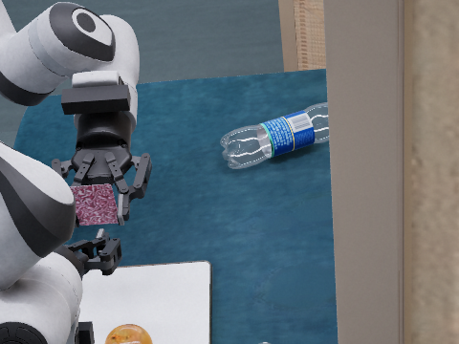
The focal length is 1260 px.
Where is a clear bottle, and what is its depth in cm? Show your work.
Position in the image: (250, 140)
Opposite edges: (271, 119), (282, 153)
Size in the image = √((282 - 271)² + (153 - 119)²) = 36 px
Actual size ≈ 5.8 cm
Depth = focal length × actual size / size in the image = 1260 × 5.8 / 36 = 203.0 cm
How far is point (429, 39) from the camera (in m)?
0.608
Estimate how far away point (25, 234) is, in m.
1.196
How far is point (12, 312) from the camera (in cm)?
119.8
